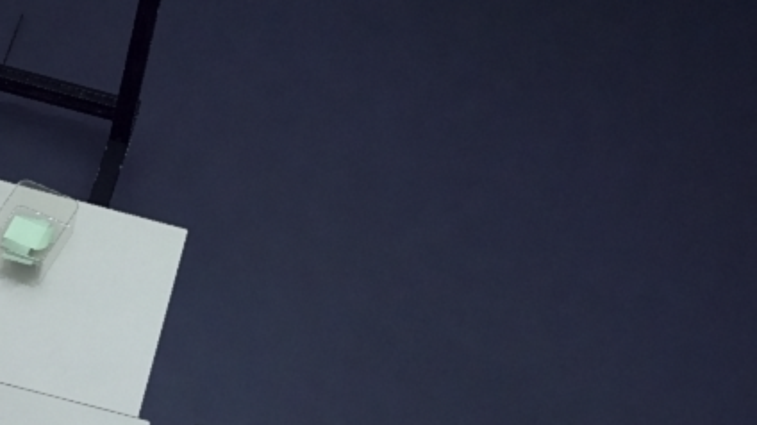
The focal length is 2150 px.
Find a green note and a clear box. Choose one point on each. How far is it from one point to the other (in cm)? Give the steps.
Green note: at (38, 240), depth ≈ 323.0 cm
Clear box: at (18, 200), depth ≈ 327.1 cm
Gap across the image ≈ 7.1 cm
Depth gap = 327.1 − 323.0 = 4.1 cm
Total distance = √(gap across the image² + depth gap²) = √(7.1² + 4.1²) = 8.2 cm
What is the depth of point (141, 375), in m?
3.111
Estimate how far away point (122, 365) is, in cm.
311.7
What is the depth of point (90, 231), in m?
3.279
